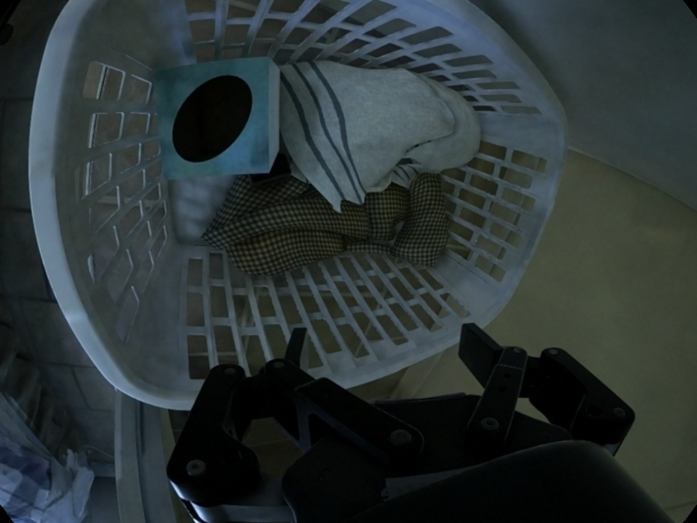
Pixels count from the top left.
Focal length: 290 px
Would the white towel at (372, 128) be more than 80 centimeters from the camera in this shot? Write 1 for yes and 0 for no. 0
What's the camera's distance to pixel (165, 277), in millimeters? 328 millimeters.
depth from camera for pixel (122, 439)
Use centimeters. 27.2 centimeters.
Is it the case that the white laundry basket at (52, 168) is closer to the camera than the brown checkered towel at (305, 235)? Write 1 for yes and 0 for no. 1
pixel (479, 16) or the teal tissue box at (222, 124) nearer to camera Pixel (479, 16).
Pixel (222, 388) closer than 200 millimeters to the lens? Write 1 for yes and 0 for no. 1
